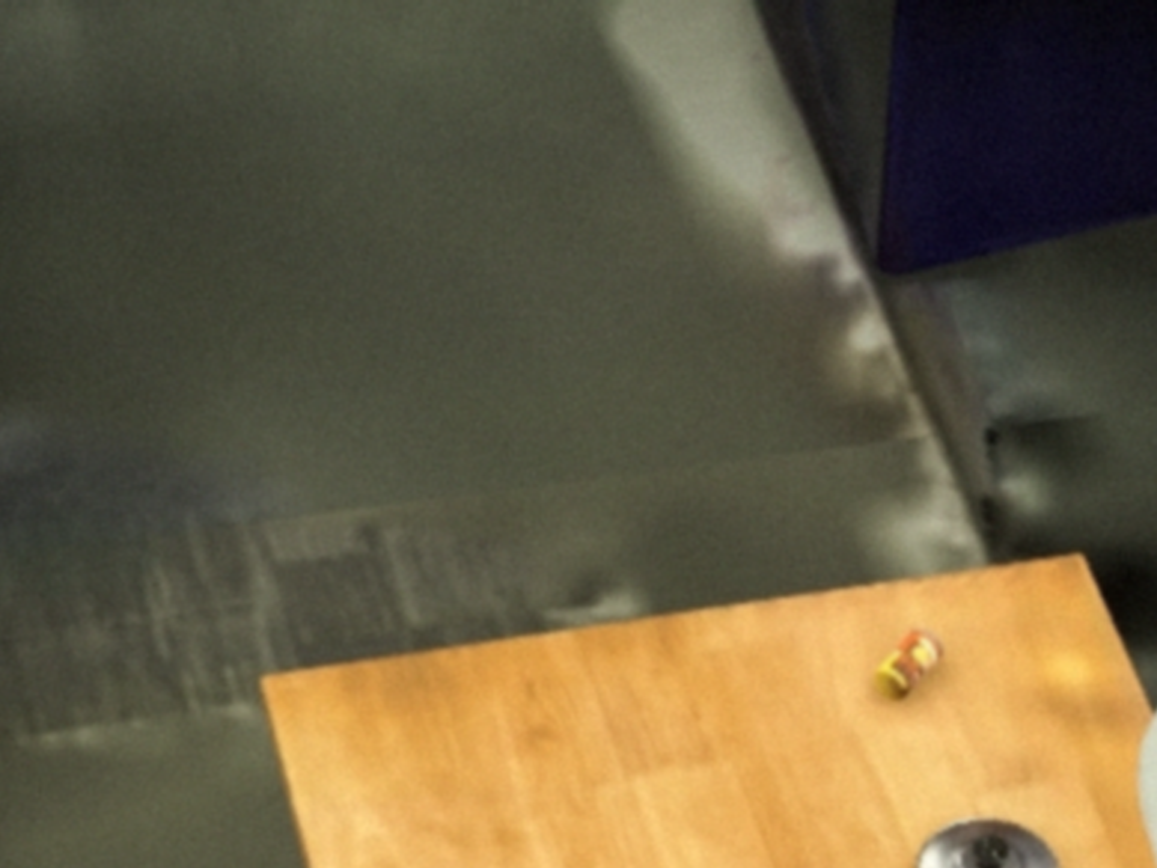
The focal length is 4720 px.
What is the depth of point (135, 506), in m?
4.505
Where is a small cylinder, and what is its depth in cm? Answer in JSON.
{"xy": [902, 679], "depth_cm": 324.1}
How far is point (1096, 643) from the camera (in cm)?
330.7
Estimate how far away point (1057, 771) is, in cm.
321.8
